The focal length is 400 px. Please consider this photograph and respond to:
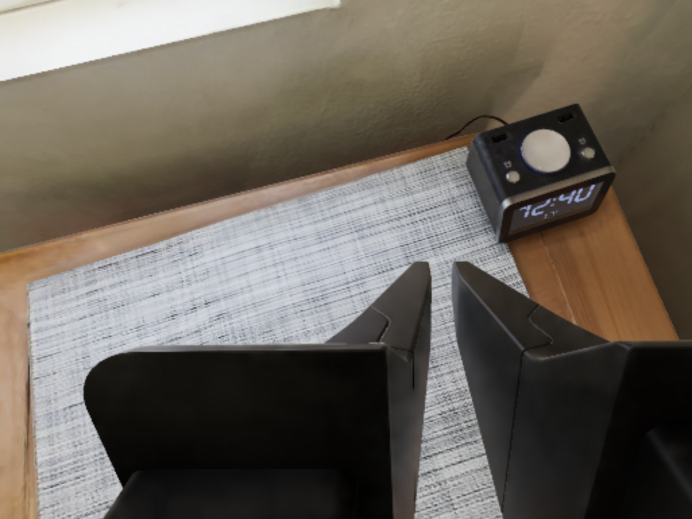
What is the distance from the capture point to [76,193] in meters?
0.52

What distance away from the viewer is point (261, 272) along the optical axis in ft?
1.28

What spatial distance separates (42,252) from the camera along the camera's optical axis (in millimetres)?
440

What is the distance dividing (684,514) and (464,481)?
0.33 m

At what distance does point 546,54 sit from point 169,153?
16.88 inches

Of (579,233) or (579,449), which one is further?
(579,233)

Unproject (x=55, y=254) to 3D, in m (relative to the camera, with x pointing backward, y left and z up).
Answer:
(-0.437, 0.276, 0.007)

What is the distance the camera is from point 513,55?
399mm

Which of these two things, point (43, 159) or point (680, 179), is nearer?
point (43, 159)

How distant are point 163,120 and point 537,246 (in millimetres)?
382

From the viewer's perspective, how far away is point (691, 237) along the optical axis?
570 mm

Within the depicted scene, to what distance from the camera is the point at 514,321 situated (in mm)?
65

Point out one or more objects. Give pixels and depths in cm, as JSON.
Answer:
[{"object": "black alarm clock", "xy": [528, 166], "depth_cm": 30.3}]

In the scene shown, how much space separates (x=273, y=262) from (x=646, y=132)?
2.172 ft

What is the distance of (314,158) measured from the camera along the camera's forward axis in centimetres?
52.9

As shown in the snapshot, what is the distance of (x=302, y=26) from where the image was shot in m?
0.34

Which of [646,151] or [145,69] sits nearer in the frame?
[145,69]

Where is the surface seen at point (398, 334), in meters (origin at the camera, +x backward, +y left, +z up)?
(-0.064, -0.009, -0.012)
